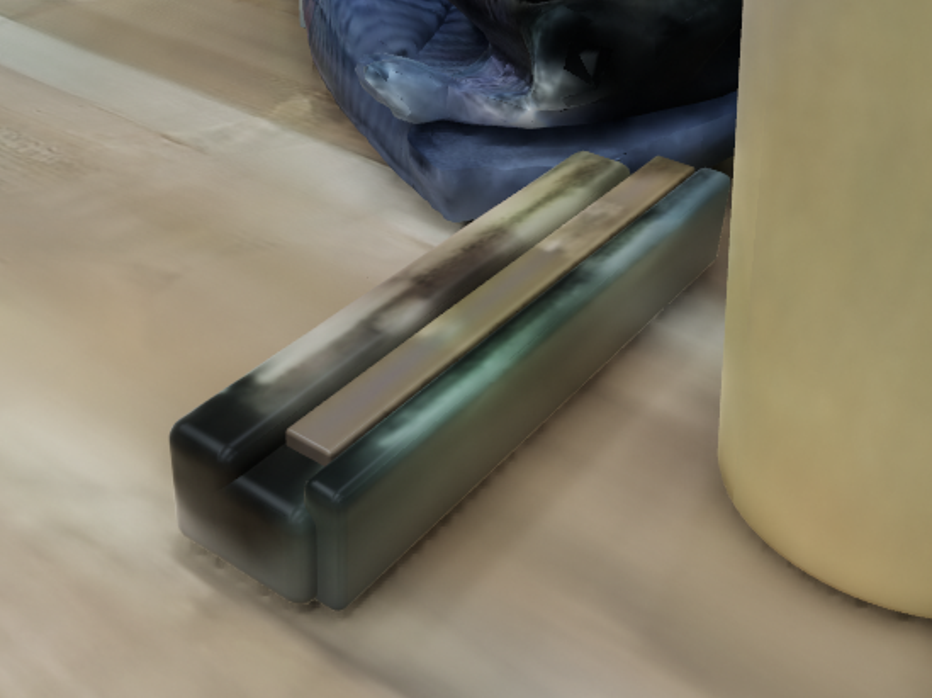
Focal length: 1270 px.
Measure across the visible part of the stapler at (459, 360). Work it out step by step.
Real span ≈ 4.3 cm
Endpoints: (384, 280), (529, 434)
Apparent span = √((529 − 384)² + (434 − 280)²) = 212 px
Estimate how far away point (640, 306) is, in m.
0.289
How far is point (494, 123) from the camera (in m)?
0.334
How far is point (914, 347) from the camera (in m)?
0.191
